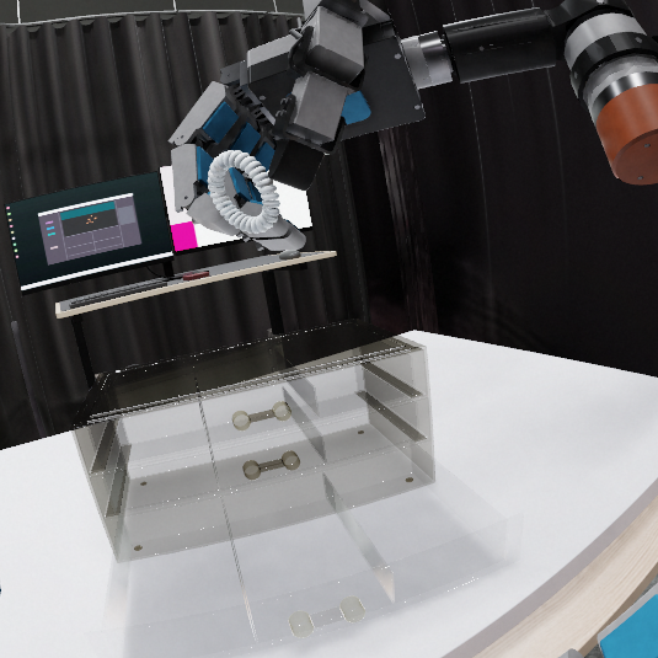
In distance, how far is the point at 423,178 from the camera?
1908 millimetres

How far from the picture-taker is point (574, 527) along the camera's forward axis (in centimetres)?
26.8

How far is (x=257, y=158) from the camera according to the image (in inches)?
15.77

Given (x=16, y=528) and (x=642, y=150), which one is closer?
(x=642, y=150)

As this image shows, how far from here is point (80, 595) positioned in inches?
10.00

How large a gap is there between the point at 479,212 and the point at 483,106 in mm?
395

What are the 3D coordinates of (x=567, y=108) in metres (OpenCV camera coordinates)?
(0.761, -0.680, 1.341)

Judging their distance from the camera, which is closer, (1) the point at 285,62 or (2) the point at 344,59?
(2) the point at 344,59

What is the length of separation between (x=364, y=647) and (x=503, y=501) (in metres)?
0.150

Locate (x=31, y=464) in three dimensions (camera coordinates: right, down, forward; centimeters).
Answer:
(-32.4, 14.9, 46.5)

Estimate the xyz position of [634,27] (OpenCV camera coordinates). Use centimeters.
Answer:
(21.4, -20.3, 25.5)

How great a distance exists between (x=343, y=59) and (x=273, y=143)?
162 millimetres

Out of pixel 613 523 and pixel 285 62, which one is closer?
pixel 613 523

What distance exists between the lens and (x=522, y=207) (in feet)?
5.315

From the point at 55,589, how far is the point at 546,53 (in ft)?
1.639

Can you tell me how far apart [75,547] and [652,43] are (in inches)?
21.13

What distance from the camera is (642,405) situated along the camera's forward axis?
406mm

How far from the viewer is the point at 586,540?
253 mm

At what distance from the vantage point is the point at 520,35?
0.296 meters

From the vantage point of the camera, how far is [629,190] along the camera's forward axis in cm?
122.9

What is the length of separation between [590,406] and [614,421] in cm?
3.9
